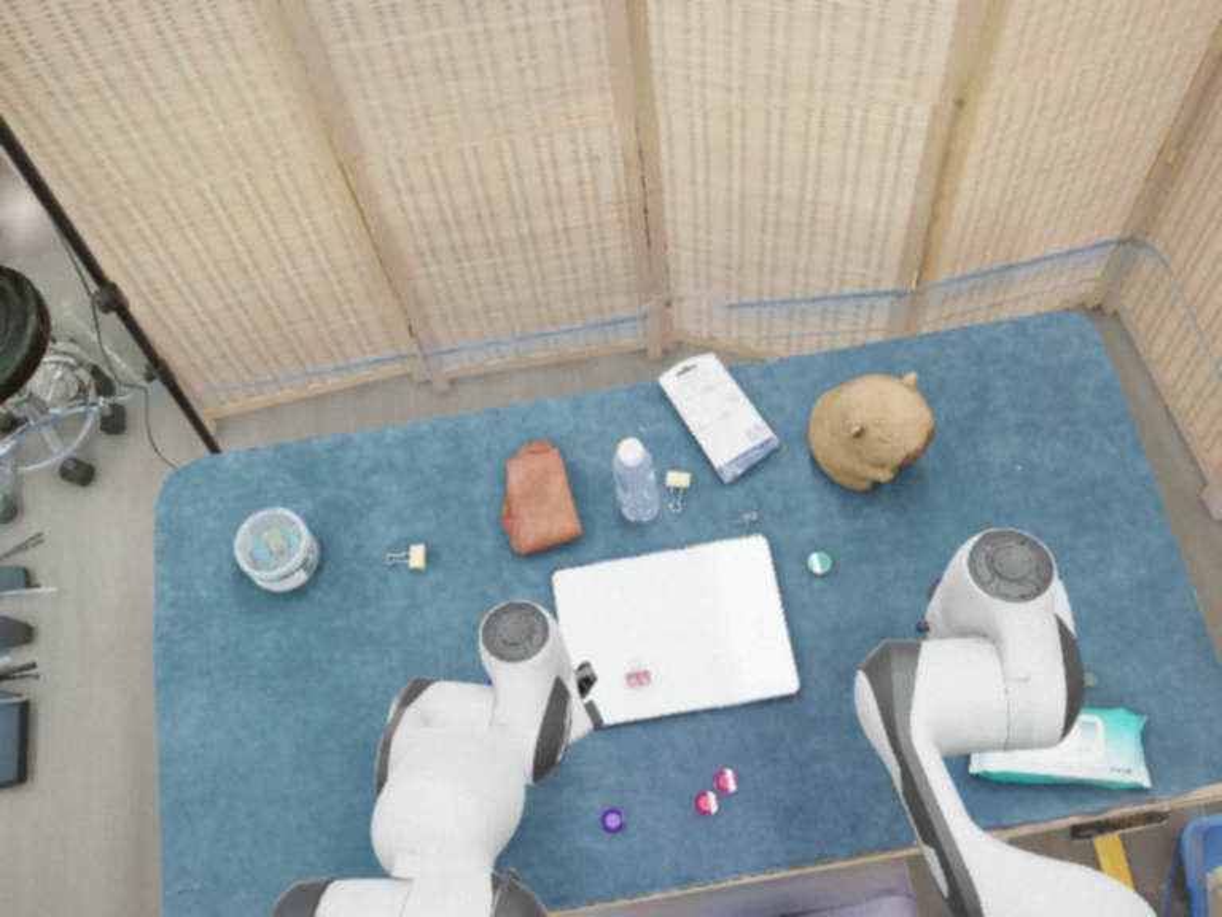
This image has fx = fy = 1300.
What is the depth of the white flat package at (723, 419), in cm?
192.4
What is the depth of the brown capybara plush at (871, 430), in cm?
174.2
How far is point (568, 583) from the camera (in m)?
1.77
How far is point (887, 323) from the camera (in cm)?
245.1
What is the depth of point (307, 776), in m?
1.69
